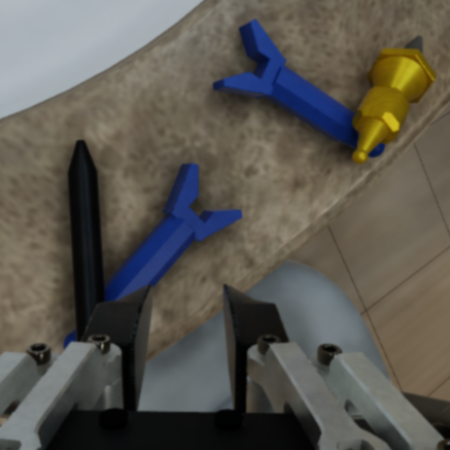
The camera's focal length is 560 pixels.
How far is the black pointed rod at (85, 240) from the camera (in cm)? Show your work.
Physical span ~ 1.2 cm
Opposite edges: (71, 241), (101, 239)
Span in pixels = sqrt((101 - 71)**2 + (241 - 239)**2) = 30 px
Distance from the camera = focal length * physical span / span in pixels = 560 * 1.2 / 30 = 22.4 cm
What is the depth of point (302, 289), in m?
0.946
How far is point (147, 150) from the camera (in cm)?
25.8
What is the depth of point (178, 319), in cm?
26.8
